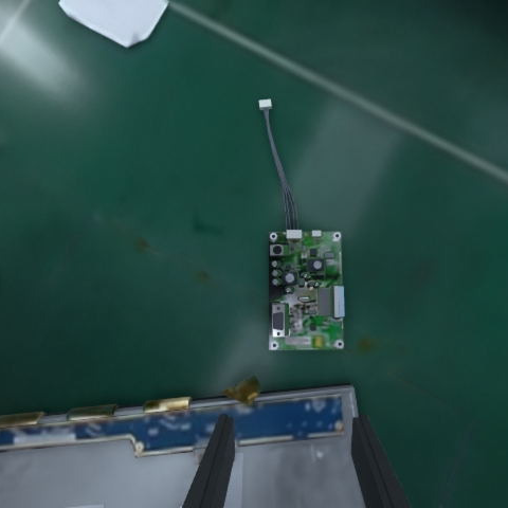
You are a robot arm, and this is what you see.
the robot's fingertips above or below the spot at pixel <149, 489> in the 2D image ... above
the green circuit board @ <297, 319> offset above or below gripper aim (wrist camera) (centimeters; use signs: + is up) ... +1.2
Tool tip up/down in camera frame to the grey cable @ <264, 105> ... up
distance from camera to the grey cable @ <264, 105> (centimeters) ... 22.2
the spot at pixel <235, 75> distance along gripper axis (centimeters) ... 16.7
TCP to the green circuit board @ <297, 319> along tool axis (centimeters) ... 10.2
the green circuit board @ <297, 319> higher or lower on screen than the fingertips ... higher
